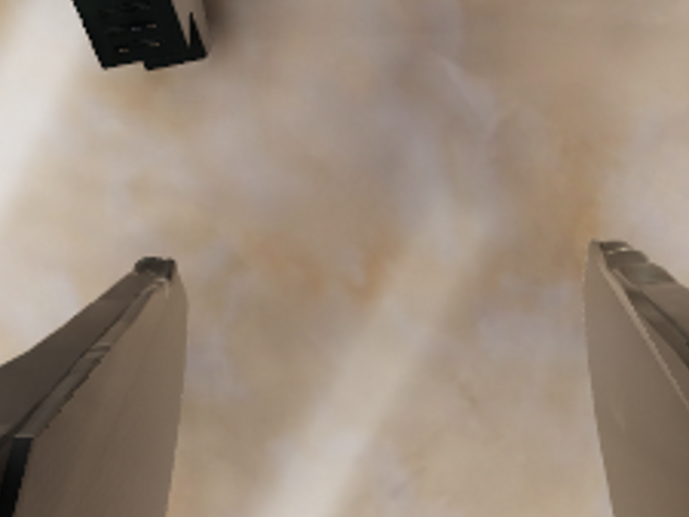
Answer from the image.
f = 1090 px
Please tell me the depth of the surface at (543, 185) as seen from the camera.
A) 0.36m
B) 0.18m
C) 0.04m
D) 0.09m
B
Please tell me the depth of the surface at (163, 81) as seen from the camera.
A) 0.36m
B) 0.18m
B
Please tell me the depth of the surface at (601, 390) as seen from the camera.
A) 0.14m
B) 0.81m
C) 0.45m
D) 0.25m
A
Please tell me the depth of the surface at (436, 383) as seen from the camera.
A) 0.37m
B) 0.18m
B
Please tell me the depth of the surface at (362, 38) as seen from the camera.
A) 0.18m
B) 0.39m
A
Please tell me the depth of the surface at (329, 44) as seen from the camera.
A) 0.64m
B) 0.34m
C) 0.18m
C
